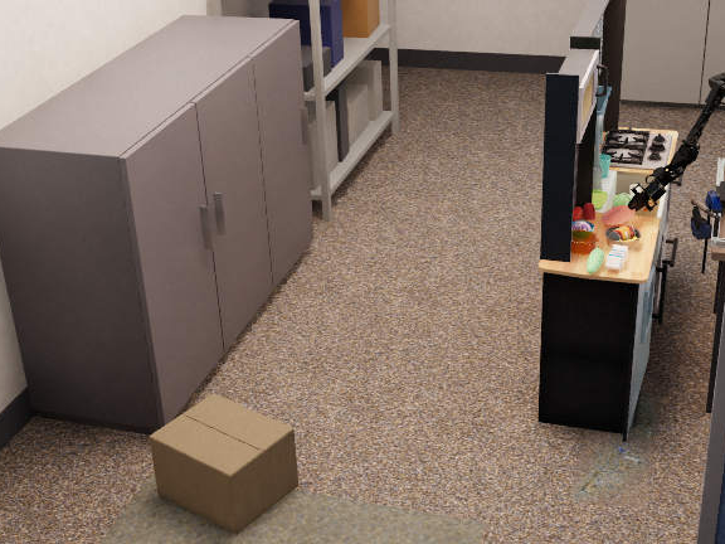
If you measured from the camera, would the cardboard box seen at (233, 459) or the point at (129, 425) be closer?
the cardboard box seen at (233, 459)
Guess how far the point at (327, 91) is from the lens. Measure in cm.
around 452 centimeters
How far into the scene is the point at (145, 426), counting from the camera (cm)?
around 337 centimeters
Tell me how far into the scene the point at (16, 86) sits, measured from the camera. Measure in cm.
around 328 centimeters
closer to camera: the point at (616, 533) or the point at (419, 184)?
the point at (616, 533)
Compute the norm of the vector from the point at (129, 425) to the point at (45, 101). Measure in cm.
around 99 centimeters
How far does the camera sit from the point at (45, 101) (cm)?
around 338 centimeters
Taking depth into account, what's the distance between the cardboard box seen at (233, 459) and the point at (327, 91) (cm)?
around 196 centimeters
